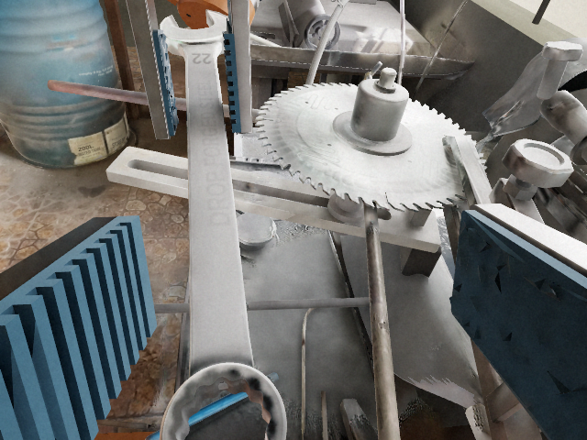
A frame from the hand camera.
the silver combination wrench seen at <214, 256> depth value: 129 millimeters.
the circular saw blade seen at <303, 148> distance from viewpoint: 322 millimeters.
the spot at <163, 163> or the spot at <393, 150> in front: The spot at <393, 150>.
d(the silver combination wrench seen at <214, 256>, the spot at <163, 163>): 339 millimeters.
